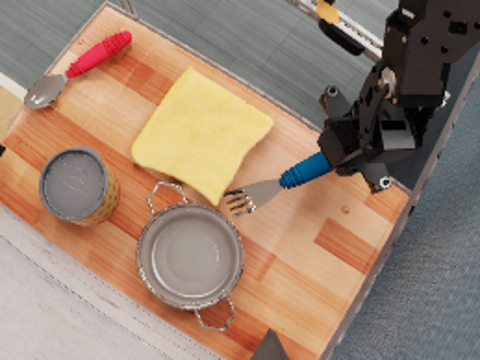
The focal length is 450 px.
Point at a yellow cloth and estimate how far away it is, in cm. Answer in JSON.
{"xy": [191, 149], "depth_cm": 44.6}
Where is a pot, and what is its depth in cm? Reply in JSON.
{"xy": [195, 236], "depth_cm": 44.9}
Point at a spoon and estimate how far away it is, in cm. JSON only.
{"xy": [36, 97], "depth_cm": 43.8}
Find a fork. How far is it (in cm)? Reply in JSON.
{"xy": [258, 190], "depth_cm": 42.4}
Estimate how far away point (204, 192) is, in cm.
44.3
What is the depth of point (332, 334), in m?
0.459
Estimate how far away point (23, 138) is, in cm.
43.5
